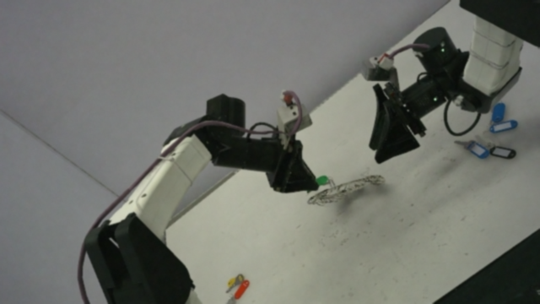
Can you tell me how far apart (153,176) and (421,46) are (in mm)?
448

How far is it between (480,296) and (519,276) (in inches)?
2.56

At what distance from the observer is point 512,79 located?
2.179 feet

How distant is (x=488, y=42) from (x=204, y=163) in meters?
0.42

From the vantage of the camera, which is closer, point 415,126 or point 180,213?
point 415,126

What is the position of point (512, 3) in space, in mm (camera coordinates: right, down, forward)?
(246, -150, 459)

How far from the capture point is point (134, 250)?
530mm

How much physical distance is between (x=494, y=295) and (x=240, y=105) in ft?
1.68

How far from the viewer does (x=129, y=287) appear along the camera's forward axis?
560 millimetres

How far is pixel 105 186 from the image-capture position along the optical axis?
4.315ft

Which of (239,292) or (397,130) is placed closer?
(397,130)

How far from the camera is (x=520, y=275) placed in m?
0.69

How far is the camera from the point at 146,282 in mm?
534

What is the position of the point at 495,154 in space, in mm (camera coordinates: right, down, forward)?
(423, 6, 850)

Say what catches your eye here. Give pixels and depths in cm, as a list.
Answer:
- key [480, 153]: 87.2 cm
- grey round keyring [367, 180]: 88.6 cm

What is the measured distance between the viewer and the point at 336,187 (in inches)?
35.49

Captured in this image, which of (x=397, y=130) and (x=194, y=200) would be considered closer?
(x=397, y=130)

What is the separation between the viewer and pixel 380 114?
819 millimetres
